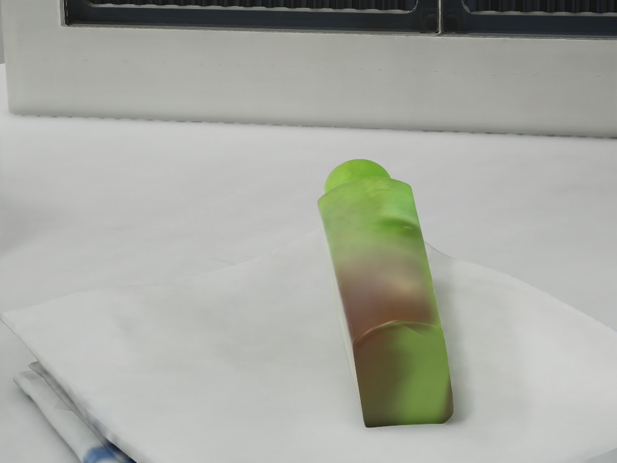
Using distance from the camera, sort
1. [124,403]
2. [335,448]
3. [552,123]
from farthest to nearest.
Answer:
[552,123], [124,403], [335,448]

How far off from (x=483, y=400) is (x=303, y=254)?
0.395 feet

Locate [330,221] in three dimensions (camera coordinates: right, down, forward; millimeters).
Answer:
(6, -3, 477)

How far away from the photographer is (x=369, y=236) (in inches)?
18.08

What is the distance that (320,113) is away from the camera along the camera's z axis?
0.874 metres

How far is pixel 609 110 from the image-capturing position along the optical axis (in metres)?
0.829

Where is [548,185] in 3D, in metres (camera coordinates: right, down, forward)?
(0.100, -0.019, 0.746)

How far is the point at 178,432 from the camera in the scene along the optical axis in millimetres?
440

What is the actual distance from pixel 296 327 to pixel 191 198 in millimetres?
242

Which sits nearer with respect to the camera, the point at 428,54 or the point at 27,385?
the point at 27,385

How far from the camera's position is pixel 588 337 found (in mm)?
475

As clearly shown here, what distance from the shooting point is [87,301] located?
52.2cm

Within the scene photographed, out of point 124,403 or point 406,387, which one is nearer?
point 406,387

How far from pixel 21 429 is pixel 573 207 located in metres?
0.293

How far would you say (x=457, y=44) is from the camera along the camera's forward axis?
84.5 cm

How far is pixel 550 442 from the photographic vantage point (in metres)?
0.427

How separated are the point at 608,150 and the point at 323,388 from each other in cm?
38.2

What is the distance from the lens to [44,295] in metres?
0.614

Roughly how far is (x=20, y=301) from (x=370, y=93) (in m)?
0.300

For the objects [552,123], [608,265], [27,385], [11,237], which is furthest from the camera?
[552,123]

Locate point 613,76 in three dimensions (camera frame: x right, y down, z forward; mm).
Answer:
(141, -71, 825)

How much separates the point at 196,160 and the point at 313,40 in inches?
3.83

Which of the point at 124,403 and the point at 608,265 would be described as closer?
the point at 124,403
